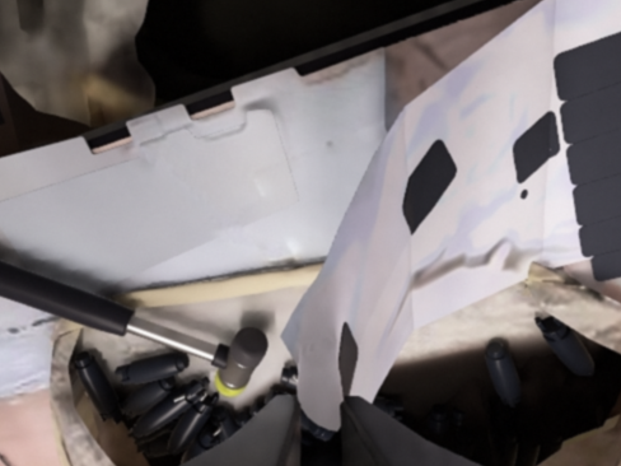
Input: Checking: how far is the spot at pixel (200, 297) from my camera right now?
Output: Roughly 11.5 inches.
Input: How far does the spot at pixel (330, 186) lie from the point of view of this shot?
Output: Close to 10.0 inches.
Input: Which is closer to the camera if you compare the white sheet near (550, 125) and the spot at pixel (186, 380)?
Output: The white sheet near (550, 125).
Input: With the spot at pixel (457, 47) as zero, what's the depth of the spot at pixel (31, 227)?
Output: By about 2.4 inches.
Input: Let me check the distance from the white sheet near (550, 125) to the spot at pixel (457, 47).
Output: That's roughly 2.7 inches.
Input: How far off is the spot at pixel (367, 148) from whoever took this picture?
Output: That's 9.5 inches.
